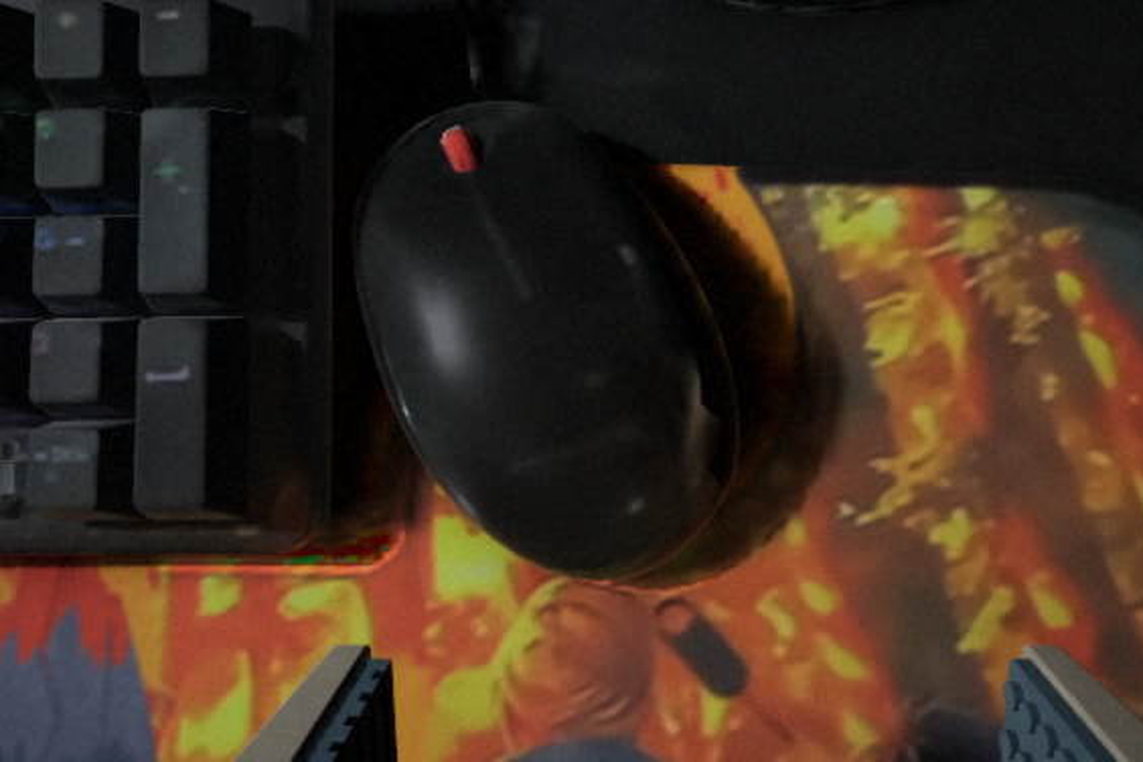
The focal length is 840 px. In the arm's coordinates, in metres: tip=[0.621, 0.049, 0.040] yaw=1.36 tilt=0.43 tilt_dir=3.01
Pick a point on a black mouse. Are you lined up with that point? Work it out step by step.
Black mouse: at (586, 448)
Spot straight below the gripper: (687, 647)
Error right in the image ≈ -0.018 m
Error up in the image ≈ 0.034 m
Image right, in the arm's axes = (cos(yaw), sin(yaw)) = (cos(1.36), sin(1.36)) = (0.209, 0.978)
Image up, in the arm's axes = (-sin(yaw), cos(yaw)) = (-0.978, 0.209)
Move = error right * image right + error up * image up = -0.018 * (0.209, 0.978) + 0.034 * (-0.978, 0.209) = (-0.037, -0.010) m
Goal = tip + move = (0.621, 0.049) + (-0.037, -0.010) = (0.584, 0.039) m
Length of the move = sqrt((-0.037)^2 + (-0.010)^2) = 0.038 m
Lined up (within 0.02 m)? 0.038 >= 0.02, so no
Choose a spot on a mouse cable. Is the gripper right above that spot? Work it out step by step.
Mouse cable: at (473, 59)
Spot straight below the gripper: (687, 647)
Error right in the image ≈ -0.047 m
Error up in the image ≈ 0.126 m
Image right, in the arm's axes = (cos(yaw), sin(yaw)) = (cos(1.36), sin(1.36)) = (0.209, 0.978)
Image up, in the arm's axes = (-sin(yaw), cos(yaw)) = (-0.978, 0.209)
Move = error right * image right + error up * image up = -0.047 * (0.209, 0.978) + 0.126 * (-0.978, 0.209) = (-0.133, -0.020) m
Goal = tip + move = (0.621, 0.049) + (-0.133, -0.020) = (0.488, 0.029) m
Length of the move = sqrt((-0.133)^2 + (-0.020)^2) = 0.134 m
Lined up (within 0.02 m)? 0.134 >= 0.02, so no
